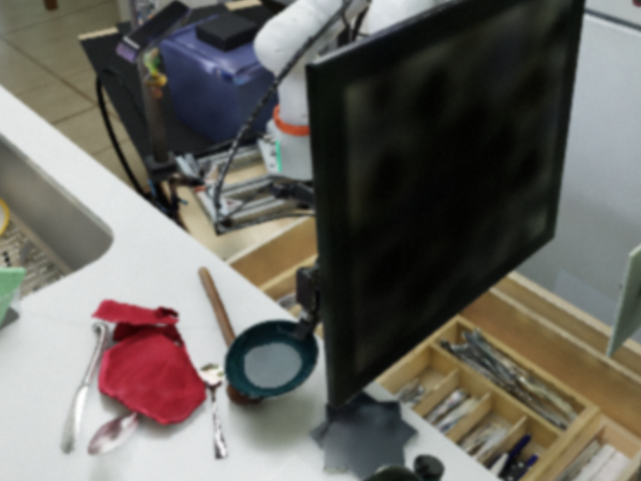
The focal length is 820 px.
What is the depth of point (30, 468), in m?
1.048
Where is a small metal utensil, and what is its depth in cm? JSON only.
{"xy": [209, 378], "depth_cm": 116.6}
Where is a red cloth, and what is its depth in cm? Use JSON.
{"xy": [171, 378], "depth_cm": 113.4}
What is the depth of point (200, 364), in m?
1.191
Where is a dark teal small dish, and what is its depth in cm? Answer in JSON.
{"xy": [293, 359], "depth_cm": 111.5}
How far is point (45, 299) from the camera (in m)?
1.309
